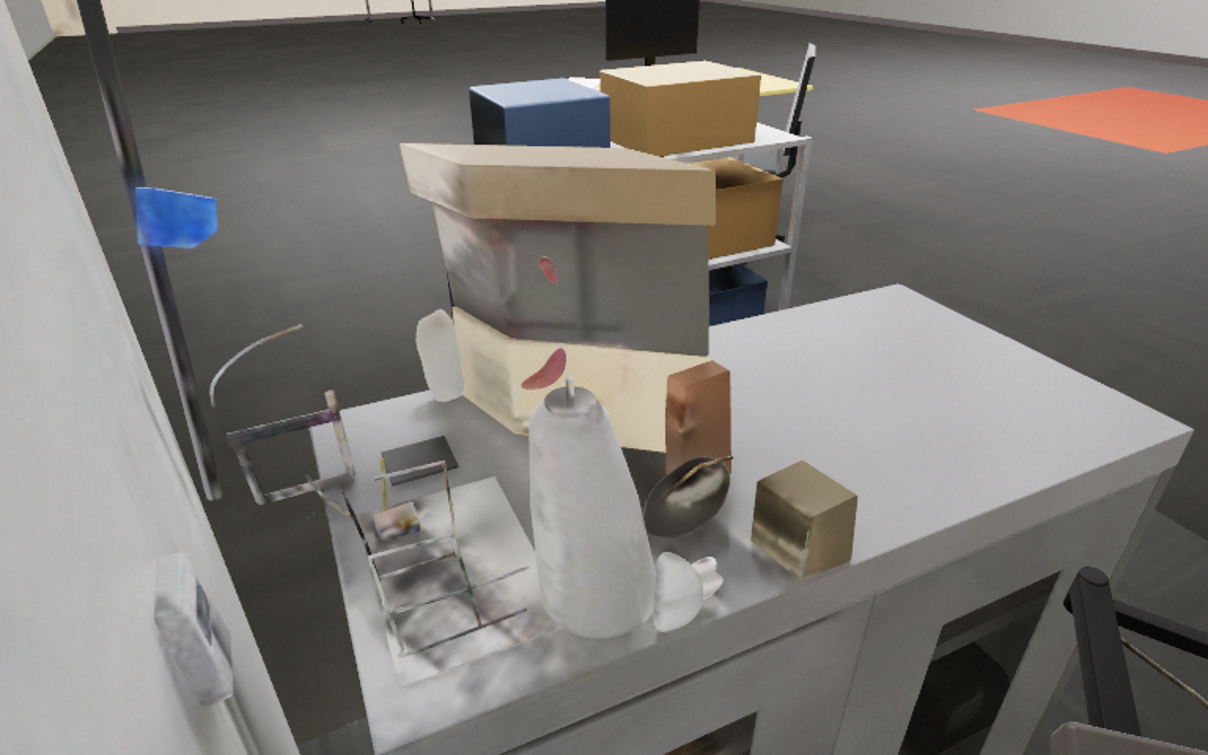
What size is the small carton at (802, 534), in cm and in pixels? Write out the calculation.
Physical size ≈ 9.9 cm
Opposite edges: (798, 578), (810, 464)
Size in the image = √((810 - 798)² + (578 - 464)²) = 115 px
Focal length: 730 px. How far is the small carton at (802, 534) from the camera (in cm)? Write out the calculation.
Depth = focal length × physical size / size in the image = 730 × 9.9 / 115 = 62.8 cm
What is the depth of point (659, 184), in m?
0.634
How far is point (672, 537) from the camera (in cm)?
66.8
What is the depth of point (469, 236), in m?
0.730
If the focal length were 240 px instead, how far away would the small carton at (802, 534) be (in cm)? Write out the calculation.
Depth = focal length × physical size / size in the image = 240 × 9.9 / 115 = 20.7 cm
